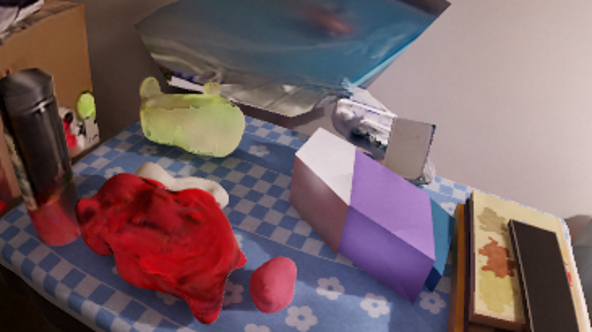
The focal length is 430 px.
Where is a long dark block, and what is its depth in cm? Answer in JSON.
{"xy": [547, 314], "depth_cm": 33.6}
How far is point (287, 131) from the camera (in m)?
0.684
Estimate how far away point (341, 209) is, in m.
0.442
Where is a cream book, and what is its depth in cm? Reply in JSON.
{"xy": [505, 310], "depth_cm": 35.2}
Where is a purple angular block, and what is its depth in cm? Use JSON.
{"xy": [375, 225], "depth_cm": 41.9}
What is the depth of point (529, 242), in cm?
42.0
